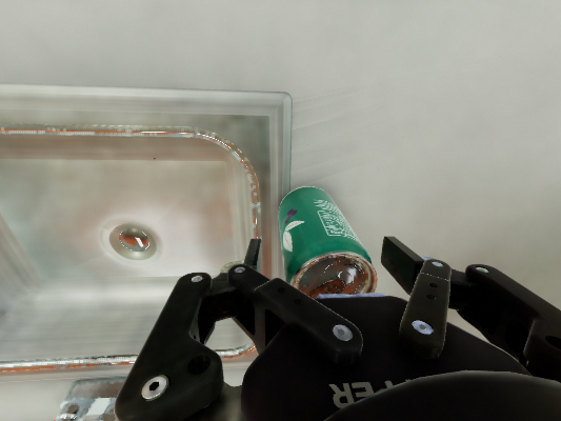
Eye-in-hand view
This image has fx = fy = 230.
Seen from the camera, the spot at pixel x=80, y=303 lies at a depth of 0.399 m.
The distance of the spot at pixel x=529, y=5 from the spot at pixel x=256, y=241 is about 0.262 m.
The z-distance from the camera to the spot at pixel x=256, y=241 is 0.145 m.
From the lens, the spot at pixel x=128, y=3 is about 0.156 m away.
Out of the spot at pixel x=216, y=286 and the spot at pixel x=481, y=138, the one further from the camera is the spot at pixel x=481, y=138.
As far as I can tell, the spot at pixel x=340, y=279 is 0.131 m from the camera.
Looking through the camera, the spot at pixel x=529, y=5 is about 0.155 m away.
Straight-line distance, the spot at pixel x=128, y=3 to the spot at pixel x=340, y=279: 0.225 m.
